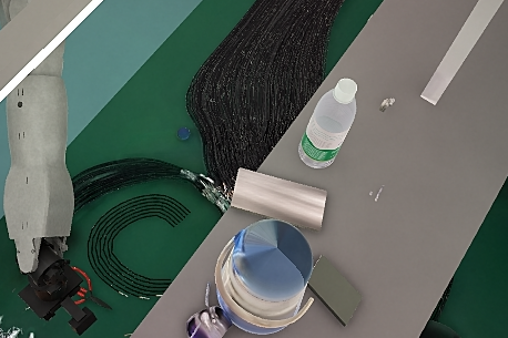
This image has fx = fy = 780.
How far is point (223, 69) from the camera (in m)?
1.978
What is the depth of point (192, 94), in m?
1.930
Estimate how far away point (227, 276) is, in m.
1.125
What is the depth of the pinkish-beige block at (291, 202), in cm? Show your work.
Physical span ≈ 15.3 cm
Endpoints: (234, 187), (323, 211)
Span in the image = √((323 − 234)² + (211 − 187)²) = 92 px
Distance from the camera = focal length × physical span / span in the image = 780 × 15.3 / 92 = 129.7 cm
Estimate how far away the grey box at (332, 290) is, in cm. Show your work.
Physical span ≈ 5.5 cm
Endpoints: (321, 301), (346, 278)
Span in the image = √((346 − 321)² + (301 − 278)²) = 34 px
Distance from the camera = focal length × physical span / span in the image = 780 × 5.5 / 34 = 126.2 cm
